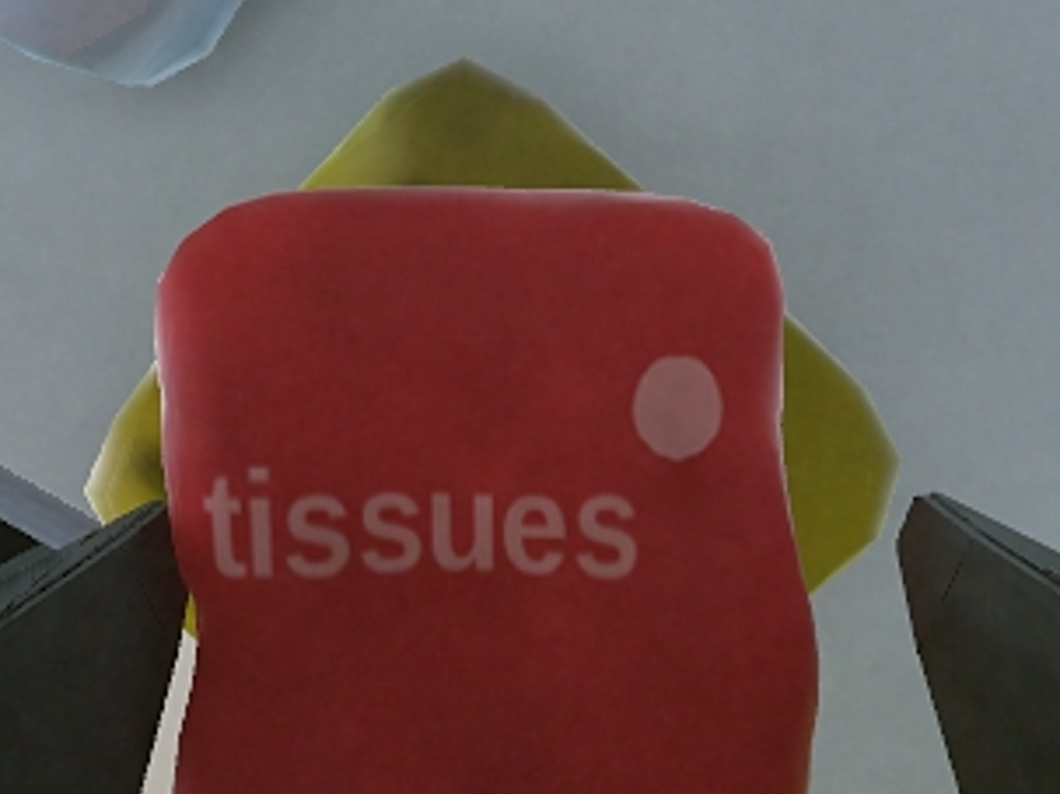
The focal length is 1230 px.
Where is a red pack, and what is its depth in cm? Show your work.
Position in the image: (596, 722)
Opposite edges: (178, 566), (800, 566)
Size in pixels = 800 − 178 = 622 px
Actual size ≈ 6.7 cm
Distance = focal length × actual size / size in pixels = 1230 × 6.7 / 622 = 13.2 cm
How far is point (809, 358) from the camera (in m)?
0.19
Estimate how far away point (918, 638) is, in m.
0.14
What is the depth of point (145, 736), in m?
0.14
